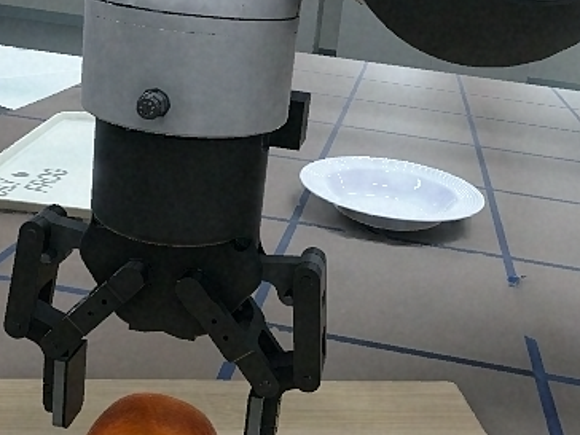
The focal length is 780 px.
Depth of the white round plate at (402, 193) from the viewer (cm)? Reply in plain English.

99.5 cm or so.

From this vantage point, how far off is point (203, 227) (cm)? Reply in plain English.

Estimated at 31.7 cm.

How far does the white round plate at (402, 193) sit from point (389, 128) (cm)? Reply in plain English.

Around 38.5 cm, point to point.

Is distance camera to point (332, 66) smaller than 470 cm?

yes

From the camera, how far is point (389, 128) (cm)? Reply in plain English.

Maybe 135.8 cm.

Work out whether point (386, 70) or point (411, 112) is the more distant one. Reply in plain English.

Point (386, 70), I'd say.

Determine whether point (244, 338) is located at a distance greater than 70 cm from the camera.

no

